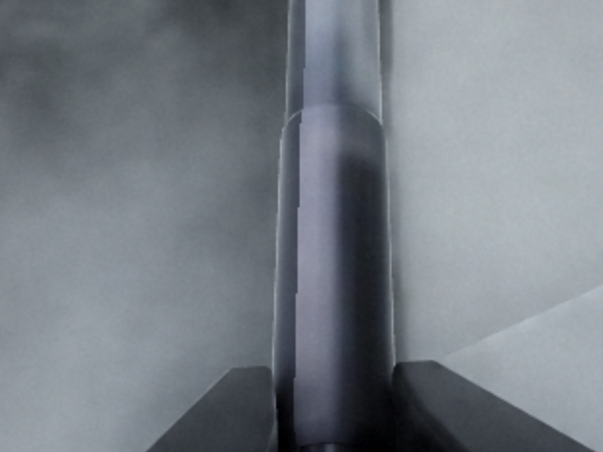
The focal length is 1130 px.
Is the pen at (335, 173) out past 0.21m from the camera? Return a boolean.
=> False
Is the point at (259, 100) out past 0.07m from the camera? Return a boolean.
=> True
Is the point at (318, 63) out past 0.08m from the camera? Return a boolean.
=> True
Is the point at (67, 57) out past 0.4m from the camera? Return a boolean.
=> False
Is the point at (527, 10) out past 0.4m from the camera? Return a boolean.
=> False
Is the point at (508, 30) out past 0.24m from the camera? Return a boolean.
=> False
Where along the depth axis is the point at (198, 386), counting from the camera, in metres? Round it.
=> 0.13m.
